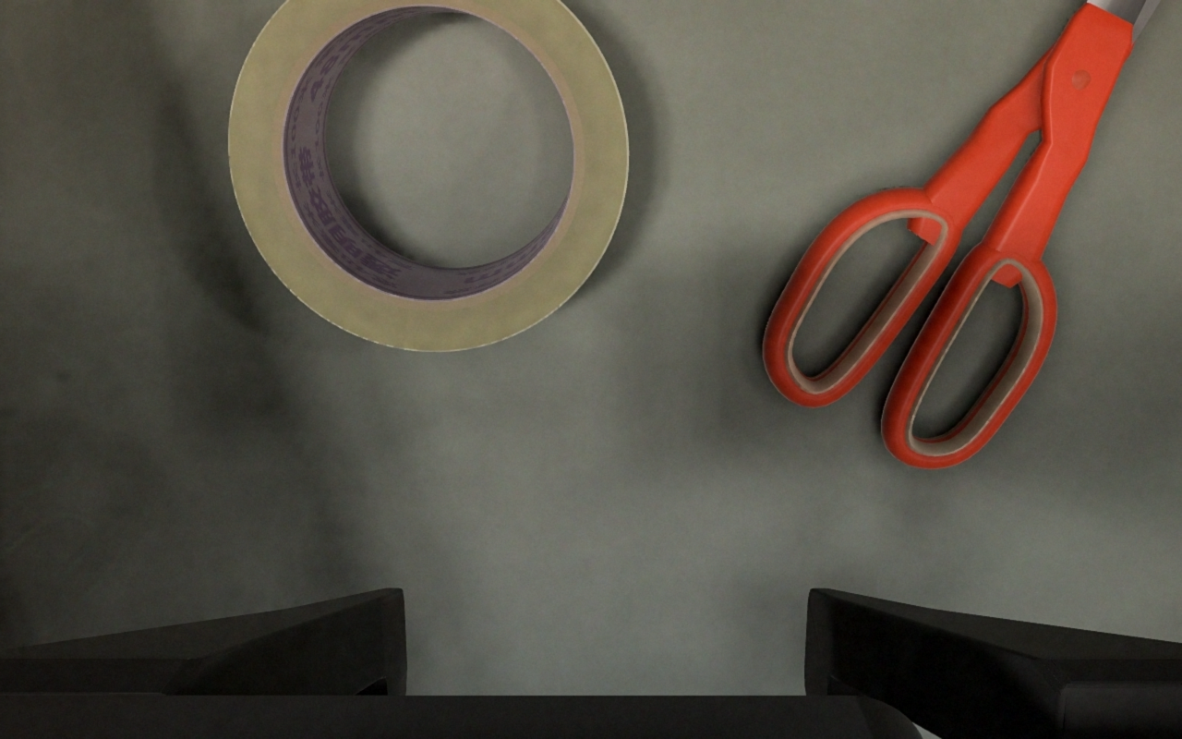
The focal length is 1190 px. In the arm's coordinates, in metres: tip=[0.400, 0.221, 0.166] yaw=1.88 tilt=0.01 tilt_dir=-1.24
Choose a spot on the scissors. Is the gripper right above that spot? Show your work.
Scissors: pixel (1095, 48)
Where the gripper would land: (602, 303)
Gap right in the image ≈ 0.141 m
Gap up in the image ≈ 0.077 m
Image right, in the arm's axes = (cos(yaw), sin(yaw)) = (cos(1.88), sin(1.88)) = (-0.304, 0.953)
Image up, in the arm's axes = (-sin(yaw), cos(yaw)) = (-0.953, -0.304)
Move = gap right × image right + gap up × image up = 0.141 × (-0.304, 0.953) + 0.077 × (-0.953, -0.304) = (-0.116, 0.111) m
Target = tip + move = (0.400, 0.221) + (-0.116, 0.111) = (0.284, 0.332) m
Length of the move = √((-0.116)² + 0.111²) = 0.161 m
Lined up (within 0.02 m)? 0.161 ≥ 0.02, so no
